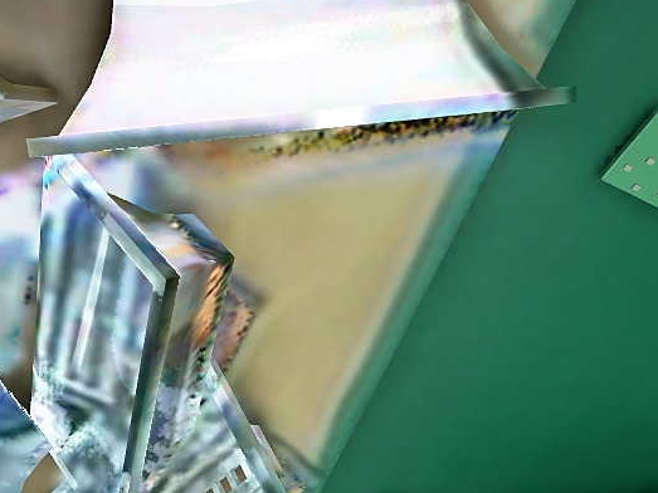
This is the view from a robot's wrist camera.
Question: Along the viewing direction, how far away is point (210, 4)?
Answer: 9.7 centimetres

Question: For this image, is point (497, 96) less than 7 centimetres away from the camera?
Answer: No

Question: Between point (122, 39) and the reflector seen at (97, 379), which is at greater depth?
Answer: The reflector seen at (97, 379)

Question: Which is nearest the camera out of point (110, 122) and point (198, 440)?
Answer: Point (110, 122)

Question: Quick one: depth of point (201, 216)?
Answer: 13.2 centimetres

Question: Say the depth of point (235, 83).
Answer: 9.4 centimetres

